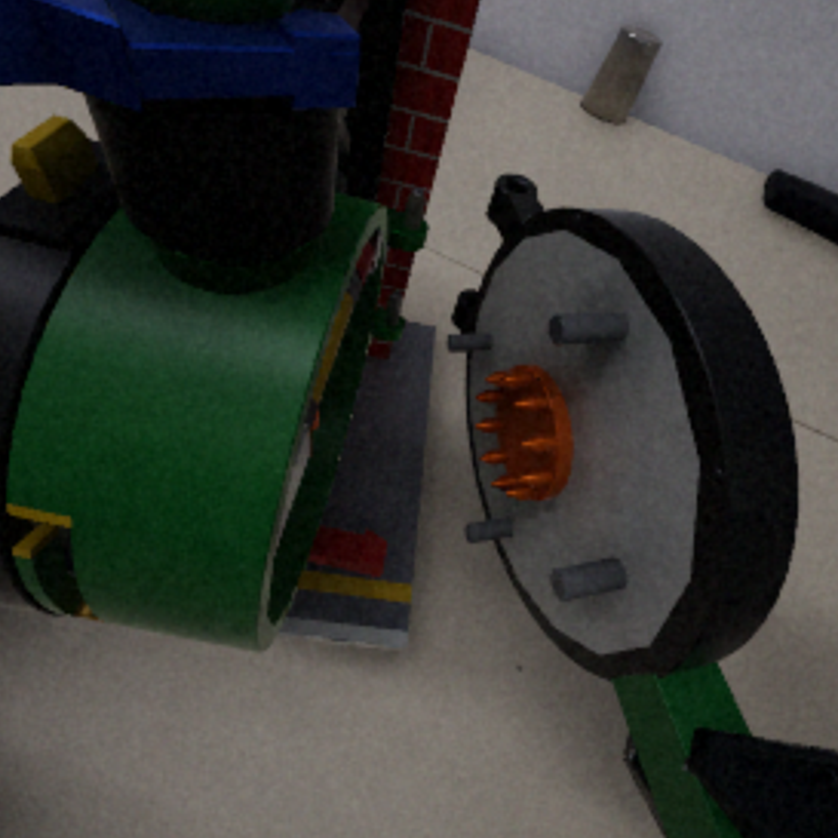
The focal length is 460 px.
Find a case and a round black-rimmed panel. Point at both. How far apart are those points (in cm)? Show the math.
Case: pixel (176, 532), depth ~ 6.0 cm
Round black-rimmed panel: pixel (606, 501), depth ~ 8.1 cm
Gap across the image ~ 6.5 cm
Depth gap = 8.1 - 6.0 = 2.1 cm
Distance = sqrt(gap across the image**2 + depth gap**2) = sqrt(6.5**2 + 2.1**2) = 6.8 cm
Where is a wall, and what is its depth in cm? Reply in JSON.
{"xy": [428, 65], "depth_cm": 12.8}
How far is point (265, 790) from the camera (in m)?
0.136
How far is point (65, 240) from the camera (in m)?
0.060
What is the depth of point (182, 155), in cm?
4.5
